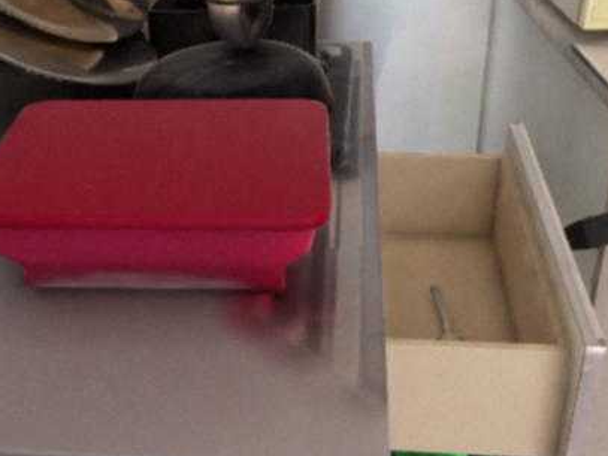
What distance is the surface at [480, 150] from the camera at? (in inches) Just the number.
57.3
Need to know the nearer one: the surface at [121, 398] or the surface at [375, 33].
surface at [121, 398]
In terms of distance to the camera, which is greater: the surface at [586, 153] or the surface at [299, 356]?
surface at [586, 153]
For the surface at [534, 133] and the surface at [135, 396], which is farther from the camera?
surface at [534, 133]
